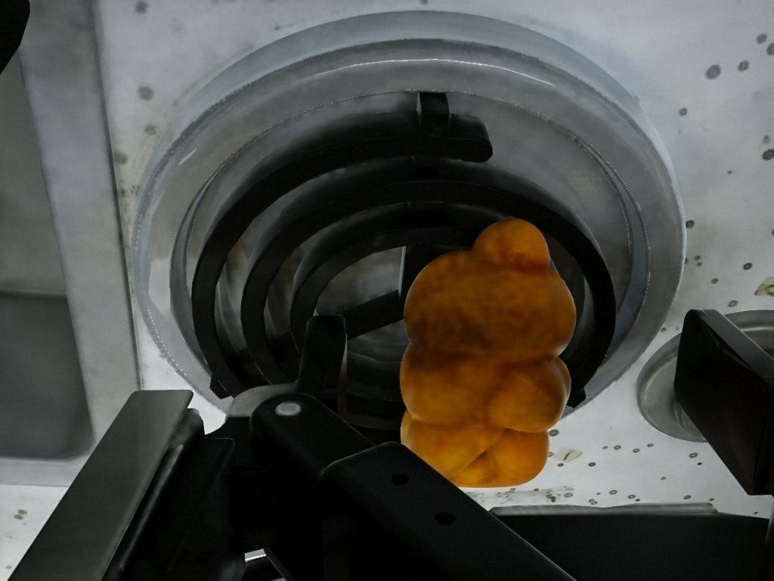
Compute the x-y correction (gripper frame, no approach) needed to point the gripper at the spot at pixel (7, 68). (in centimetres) Left: 13.7 centimetres and up: 5.0 centimetres.
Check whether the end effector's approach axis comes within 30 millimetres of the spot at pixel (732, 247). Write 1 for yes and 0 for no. 0
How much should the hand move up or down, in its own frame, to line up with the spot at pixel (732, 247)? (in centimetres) Up: 1.2 centimetres.
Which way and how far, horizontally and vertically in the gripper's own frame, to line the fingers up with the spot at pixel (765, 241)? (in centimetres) Right: 6.8 centimetres and up: 1.3 centimetres.
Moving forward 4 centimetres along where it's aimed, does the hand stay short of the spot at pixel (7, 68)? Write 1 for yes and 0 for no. 1
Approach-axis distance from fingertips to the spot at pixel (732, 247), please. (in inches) Approx. 0.9 inches.
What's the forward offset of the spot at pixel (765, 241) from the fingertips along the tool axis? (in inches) Approx. 0.8 inches.
